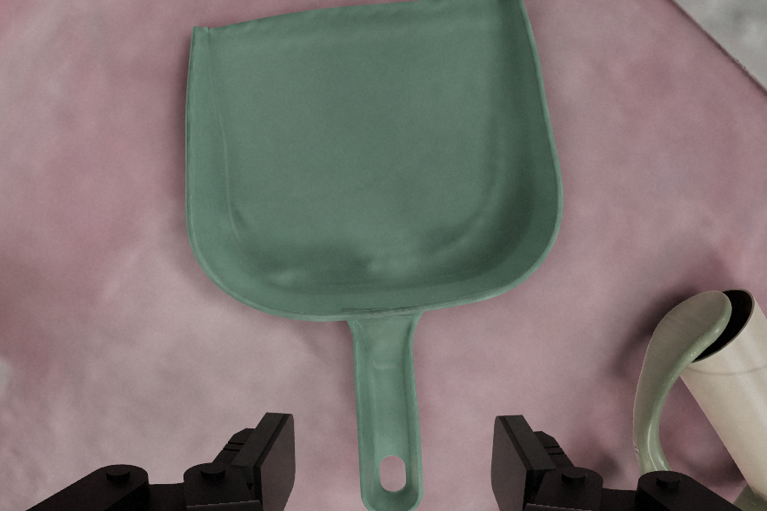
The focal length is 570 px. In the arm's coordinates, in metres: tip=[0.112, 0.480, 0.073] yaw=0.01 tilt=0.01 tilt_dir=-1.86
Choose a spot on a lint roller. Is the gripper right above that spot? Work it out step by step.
Lint roller: at (685, 328)
Spot straight below the gripper: (395, 382)
Offset right in the image ~ 0.116 m
Offset up in the image ~ 0.018 m
Image right, in the arm's axes = (cos(yaw), sin(yaw)) = (cos(0.01), sin(0.01)) = (1.000, 0.010)
Image up, in the arm's axes = (-sin(yaw), cos(yaw)) = (-0.010, 1.000)
Move = offset right * image right + offset up * image up = 0.116 * (1.000, 0.010) + 0.018 * (-0.010, 1.000) = (0.116, 0.019) m
Goal = tip + move = (0.112, 0.480) + (0.116, 0.019) = (0.228, 0.499) m
Length of the move = sqrt(0.116**2 + 0.019**2) = 0.118 m
Lined up (within 0.02 m)? 0.118 >= 0.02, so no
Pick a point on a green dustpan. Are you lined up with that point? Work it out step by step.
Green dustpan: at (339, 191)
Spot straight below the gripper: (395, 382)
Offset right in the image ~ -0.023 m
Offset up in the image ~ 0.071 m
Image right, in the arm's axes = (cos(yaw), sin(yaw)) = (cos(0.01), sin(0.01)) = (1.000, 0.010)
Image up, in the arm's axes = (-sin(yaw), cos(yaw)) = (-0.010, 1.000)
Move = offset right * image right + offset up * image up = -0.023 * (1.000, 0.010) + 0.071 * (-0.010, 1.000) = (-0.024, 0.071) m
Goal = tip + move = (0.112, 0.480) + (-0.024, 0.071) = (0.088, 0.551) m
Length of the move = sqrt((-0.024)**2 + 0.071**2) = 0.075 m
Lined up (within 0.02 m)? 0.075 >= 0.02, so no
